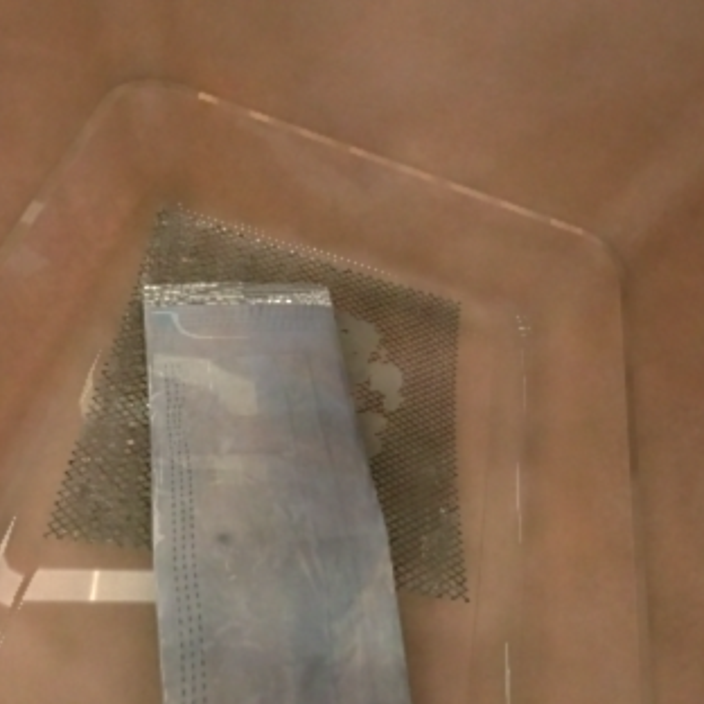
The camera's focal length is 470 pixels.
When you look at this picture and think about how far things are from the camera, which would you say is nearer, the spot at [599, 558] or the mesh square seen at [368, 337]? spot at [599, 558]
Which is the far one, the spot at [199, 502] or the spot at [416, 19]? spot at [416, 19]
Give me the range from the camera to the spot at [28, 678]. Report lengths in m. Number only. 0.097
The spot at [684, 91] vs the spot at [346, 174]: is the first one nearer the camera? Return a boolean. true
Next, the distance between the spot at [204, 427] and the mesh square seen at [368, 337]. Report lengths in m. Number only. 0.077
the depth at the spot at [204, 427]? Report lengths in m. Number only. 0.136
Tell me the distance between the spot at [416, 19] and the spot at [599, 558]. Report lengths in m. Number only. 0.157
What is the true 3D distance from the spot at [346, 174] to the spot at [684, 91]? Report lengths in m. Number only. 0.097
